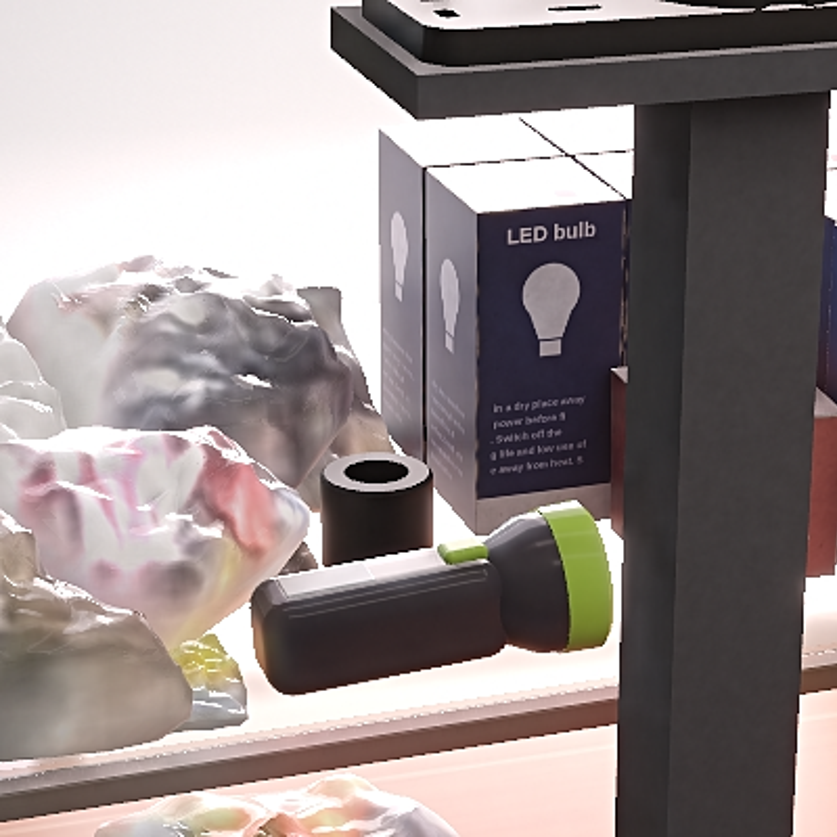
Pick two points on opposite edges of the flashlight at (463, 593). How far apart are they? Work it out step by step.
True size ~ 15.2 cm
Edge pixels: (251, 629), (610, 569)
Size in the image = sqrt((610 - 251)**2 + (629 - 569)**2) = 364 px
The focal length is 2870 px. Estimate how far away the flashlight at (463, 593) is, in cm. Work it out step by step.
Depth = focal length * true size / size in the image = 2870 * 15.2 / 364 = 119.8 cm
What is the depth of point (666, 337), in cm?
81.7
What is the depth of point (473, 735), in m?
1.20
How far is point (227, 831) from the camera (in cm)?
144.0
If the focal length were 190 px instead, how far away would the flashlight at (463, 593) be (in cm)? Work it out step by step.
Depth = focal length * true size / size in the image = 190 * 15.2 / 364 = 7.9 cm
